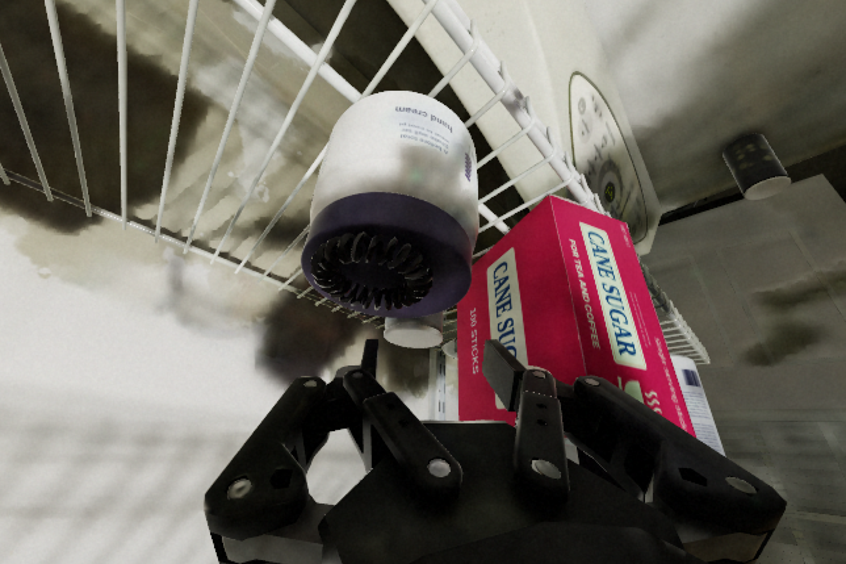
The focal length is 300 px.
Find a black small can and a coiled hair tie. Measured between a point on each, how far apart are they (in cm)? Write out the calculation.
Black small can: pixel (758, 158), depth ≈ 41.5 cm
Coiled hair tie: pixel (415, 291), depth ≈ 13.0 cm
Offset in the image plane ≈ 54.8 cm
Depth offset = 41.5 − 13.0 = 28.5 cm
Distance = √(offset in the image plane² + depth offset²) = √(54.8² + 28.5²) = 61.8 cm
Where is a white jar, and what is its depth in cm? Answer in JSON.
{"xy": [435, 171], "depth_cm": 12.7}
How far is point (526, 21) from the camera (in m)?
0.295
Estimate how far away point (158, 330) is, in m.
0.298
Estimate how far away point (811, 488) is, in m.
0.956
